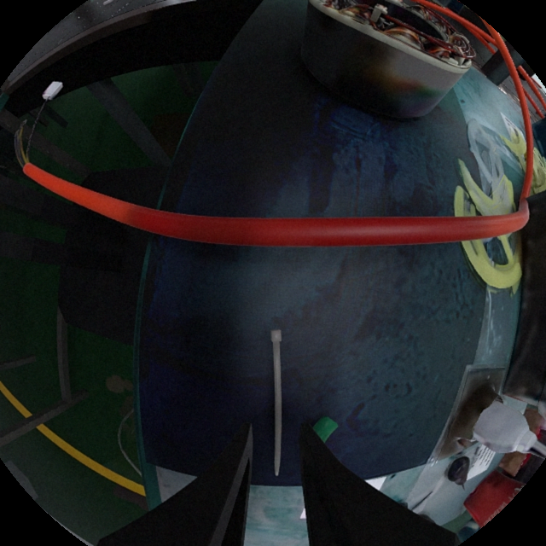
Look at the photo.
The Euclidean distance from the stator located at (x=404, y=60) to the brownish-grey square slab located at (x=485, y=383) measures 22.8 centimetres.
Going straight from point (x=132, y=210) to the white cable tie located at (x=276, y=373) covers 10.5 centimetres.
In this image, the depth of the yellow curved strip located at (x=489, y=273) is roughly 11.1 centimetres.
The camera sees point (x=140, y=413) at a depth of 10.8 centimetres.
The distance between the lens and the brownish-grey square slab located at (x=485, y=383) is 10.9 centimetres.
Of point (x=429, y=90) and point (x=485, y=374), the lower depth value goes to point (x=429, y=90).
